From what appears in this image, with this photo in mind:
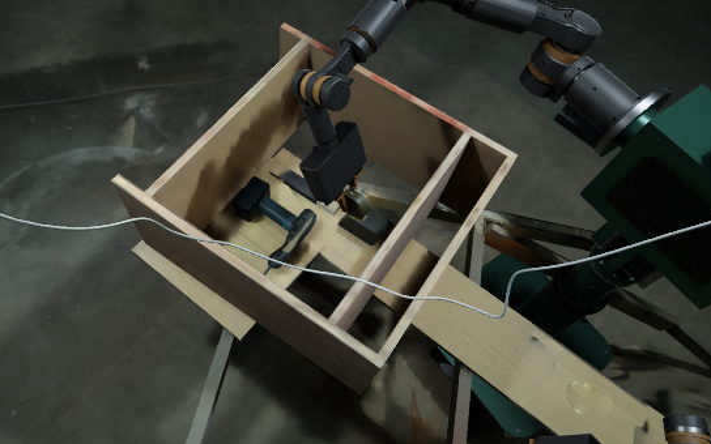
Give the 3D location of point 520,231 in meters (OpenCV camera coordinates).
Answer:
(0.441, 0.027, 1.427)

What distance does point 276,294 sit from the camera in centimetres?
91.4

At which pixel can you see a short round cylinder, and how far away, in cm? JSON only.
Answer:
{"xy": [356, 199], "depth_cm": 105.3}

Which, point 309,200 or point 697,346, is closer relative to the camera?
point 309,200

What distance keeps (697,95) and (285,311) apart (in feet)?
2.789

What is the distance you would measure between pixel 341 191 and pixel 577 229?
2.423ft

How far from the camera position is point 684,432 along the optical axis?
693mm

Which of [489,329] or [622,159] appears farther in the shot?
[489,329]

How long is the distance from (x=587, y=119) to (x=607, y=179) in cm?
12.9

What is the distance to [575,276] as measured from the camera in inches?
53.25

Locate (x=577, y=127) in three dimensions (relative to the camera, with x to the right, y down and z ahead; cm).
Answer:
(45.6, -19.5, 111.0)

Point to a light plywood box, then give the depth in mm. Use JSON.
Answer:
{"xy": [438, 153], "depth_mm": 1230}

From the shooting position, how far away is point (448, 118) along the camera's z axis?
45.00 inches

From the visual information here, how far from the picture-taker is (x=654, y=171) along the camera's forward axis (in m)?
0.980

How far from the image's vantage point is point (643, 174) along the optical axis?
1000 mm

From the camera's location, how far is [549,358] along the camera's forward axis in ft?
3.992

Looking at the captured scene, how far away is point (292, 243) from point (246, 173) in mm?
225

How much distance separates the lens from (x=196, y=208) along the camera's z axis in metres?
1.161

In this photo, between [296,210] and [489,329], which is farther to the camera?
[296,210]
